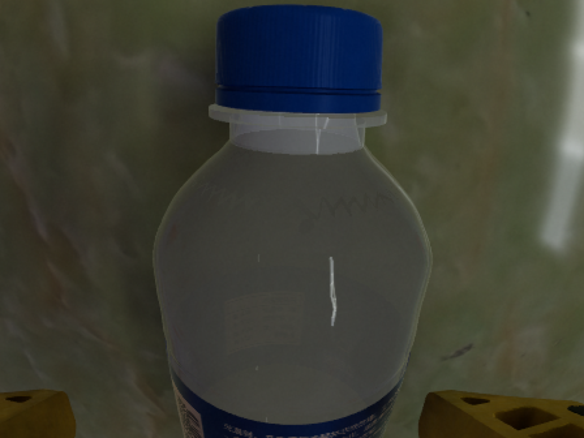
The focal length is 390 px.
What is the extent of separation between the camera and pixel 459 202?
0.104 meters

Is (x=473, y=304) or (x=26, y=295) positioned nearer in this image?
(x=473, y=304)

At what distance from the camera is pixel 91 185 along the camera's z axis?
0.379 ft

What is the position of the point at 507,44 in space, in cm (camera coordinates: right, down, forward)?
(5.8, -4.6, 8.6)

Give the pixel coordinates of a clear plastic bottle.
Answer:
[322,288]

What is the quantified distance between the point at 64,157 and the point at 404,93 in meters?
0.106

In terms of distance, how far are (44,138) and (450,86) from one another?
0.125 meters

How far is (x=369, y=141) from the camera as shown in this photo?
10.1 cm

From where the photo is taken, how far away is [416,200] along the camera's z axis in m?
0.106

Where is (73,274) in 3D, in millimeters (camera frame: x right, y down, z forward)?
(-83, 21, 131)

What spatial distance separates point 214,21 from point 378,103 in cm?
5.5

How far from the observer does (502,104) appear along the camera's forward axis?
0.092 m

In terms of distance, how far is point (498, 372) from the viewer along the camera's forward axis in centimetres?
12.6

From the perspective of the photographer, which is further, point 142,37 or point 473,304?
point 473,304

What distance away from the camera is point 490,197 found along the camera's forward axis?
102mm

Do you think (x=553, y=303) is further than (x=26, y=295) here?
No

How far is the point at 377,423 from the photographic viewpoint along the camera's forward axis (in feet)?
0.245
